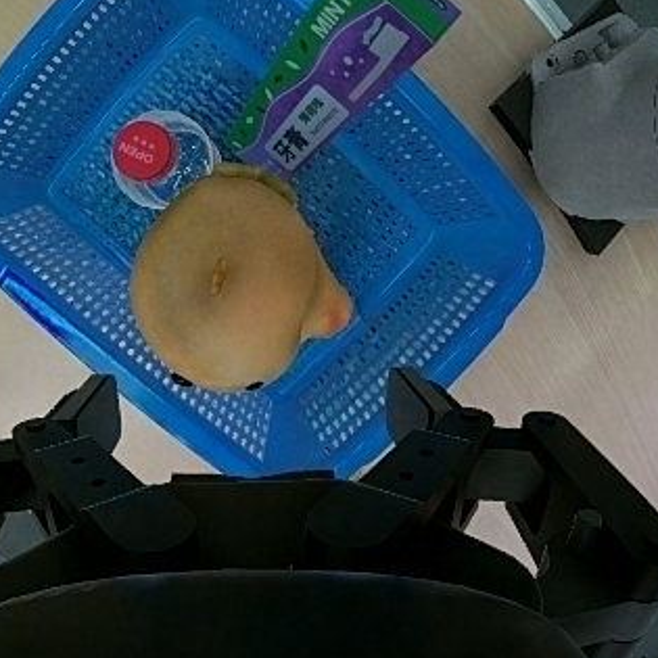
(1) Straight-line distance, the point at (x=531, y=76) to the plush duck located at (x=235, y=291)?
Solution: 34.7 cm
(2) closest to cam between the plush duck located at (x=235, y=291) and the point at (x=63, y=172)?
Solution: the plush duck located at (x=235, y=291)
(3) Which lies at the greater depth: the point at (x=656, y=458) or the point at (x=529, y=496)?
Solution: the point at (x=656, y=458)
(4) Which has more distance from the camera: the point at (x=124, y=502) or the point at (x=531, y=76)?
Solution: the point at (x=531, y=76)
(5) Which one is more distant from the lens: the point at (x=420, y=546) or the point at (x=285, y=272)?
Solution: the point at (x=285, y=272)
(6) How far from the point at (x=529, y=496) is the point at (x=420, y=546)?
Solution: 5.2 cm
